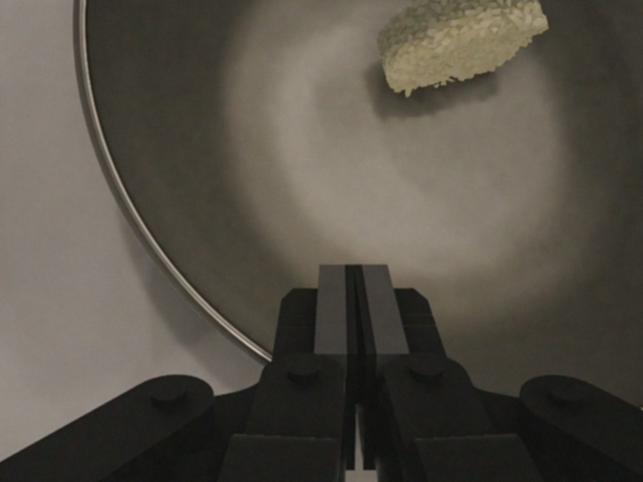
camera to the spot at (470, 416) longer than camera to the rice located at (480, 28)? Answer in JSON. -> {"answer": false}
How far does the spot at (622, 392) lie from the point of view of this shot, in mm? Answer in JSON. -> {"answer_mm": 185}
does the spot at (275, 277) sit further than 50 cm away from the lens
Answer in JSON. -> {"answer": false}
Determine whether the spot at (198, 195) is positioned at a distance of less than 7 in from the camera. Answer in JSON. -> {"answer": false}
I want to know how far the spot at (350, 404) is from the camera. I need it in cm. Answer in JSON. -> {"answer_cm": 11.3}
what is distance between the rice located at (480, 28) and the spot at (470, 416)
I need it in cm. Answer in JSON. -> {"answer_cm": 16.1}
